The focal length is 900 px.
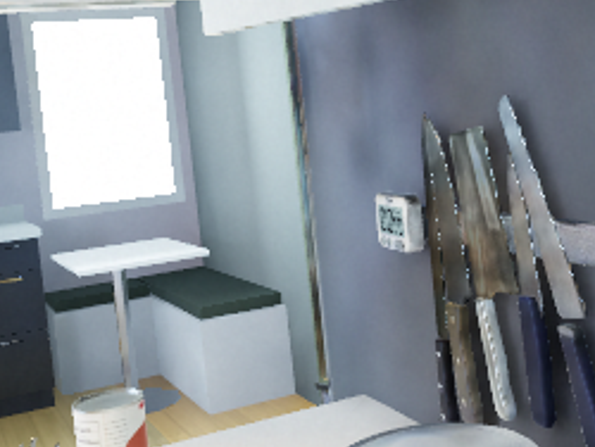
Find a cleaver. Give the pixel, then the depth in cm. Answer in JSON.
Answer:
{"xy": [489, 250], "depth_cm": 89.7}

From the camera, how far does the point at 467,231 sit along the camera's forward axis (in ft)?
3.043

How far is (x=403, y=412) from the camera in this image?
3.824 feet

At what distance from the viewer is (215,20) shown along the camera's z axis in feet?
3.378

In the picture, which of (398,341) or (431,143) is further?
(398,341)

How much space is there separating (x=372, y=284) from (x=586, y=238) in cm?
46.5

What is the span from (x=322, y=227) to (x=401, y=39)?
0.379 m

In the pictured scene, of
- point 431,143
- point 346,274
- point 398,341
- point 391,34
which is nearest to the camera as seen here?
point 431,143

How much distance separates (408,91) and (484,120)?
15.7cm

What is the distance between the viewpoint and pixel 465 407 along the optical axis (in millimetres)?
969

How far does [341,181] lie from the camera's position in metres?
1.242

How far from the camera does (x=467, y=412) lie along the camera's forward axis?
3.171 feet

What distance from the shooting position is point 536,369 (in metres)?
0.841

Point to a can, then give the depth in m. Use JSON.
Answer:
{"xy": [120, 412], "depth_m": 0.960}

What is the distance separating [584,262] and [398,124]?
35.8 centimetres

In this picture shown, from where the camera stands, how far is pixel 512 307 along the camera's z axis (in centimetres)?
90.0

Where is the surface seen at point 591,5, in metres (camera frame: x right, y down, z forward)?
(0.245, -0.181, 0.725)

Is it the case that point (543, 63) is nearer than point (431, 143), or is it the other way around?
point (543, 63)

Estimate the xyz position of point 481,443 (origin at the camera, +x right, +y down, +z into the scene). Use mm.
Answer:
(163, 193, 799)
